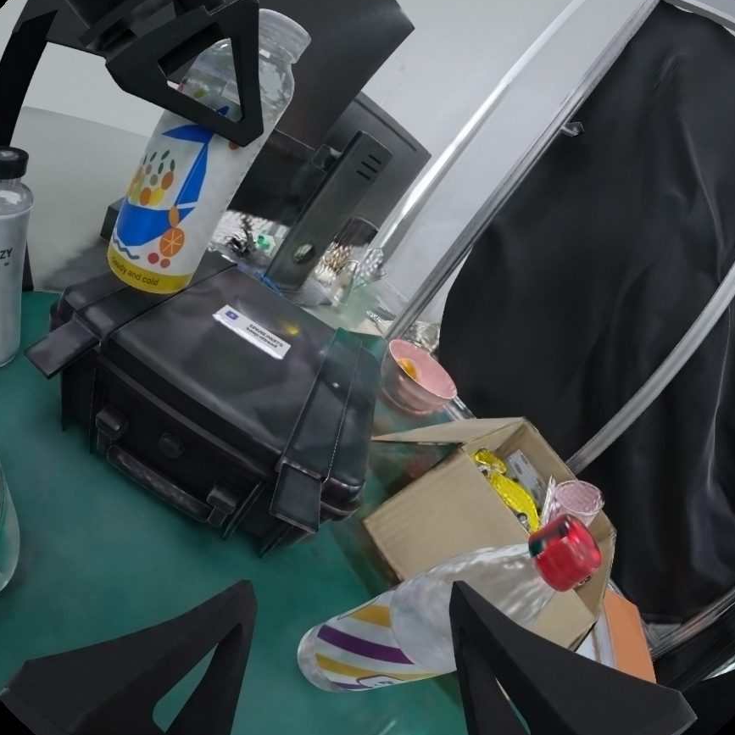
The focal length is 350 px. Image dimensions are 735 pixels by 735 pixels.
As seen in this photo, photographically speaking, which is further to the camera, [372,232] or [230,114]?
[372,232]

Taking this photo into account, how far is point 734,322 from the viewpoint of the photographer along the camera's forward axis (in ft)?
1.374

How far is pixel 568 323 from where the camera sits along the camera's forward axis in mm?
670

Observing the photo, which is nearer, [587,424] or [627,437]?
[627,437]

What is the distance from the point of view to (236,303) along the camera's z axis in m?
0.299

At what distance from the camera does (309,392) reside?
0.268m

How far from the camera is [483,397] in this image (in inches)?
30.00

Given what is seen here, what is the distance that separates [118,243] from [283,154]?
1.587ft

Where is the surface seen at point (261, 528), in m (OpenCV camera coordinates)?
(-0.086, 0.130, 0.255)

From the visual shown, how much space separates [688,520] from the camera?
0.383 m

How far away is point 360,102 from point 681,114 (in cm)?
66.5

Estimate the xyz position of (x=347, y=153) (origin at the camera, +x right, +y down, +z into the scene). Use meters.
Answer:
(-0.035, -0.355, 0.508)

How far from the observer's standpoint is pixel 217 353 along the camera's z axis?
23.7 cm

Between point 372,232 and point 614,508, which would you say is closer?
point 614,508

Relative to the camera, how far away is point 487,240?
0.721m

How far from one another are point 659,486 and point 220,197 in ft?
2.495

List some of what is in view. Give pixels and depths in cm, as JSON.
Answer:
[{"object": "pink bowl", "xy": [410, 398], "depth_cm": 56.2}, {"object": "black plastic case", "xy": [223, 353], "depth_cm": 24.1}]

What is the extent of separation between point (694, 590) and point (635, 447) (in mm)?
338
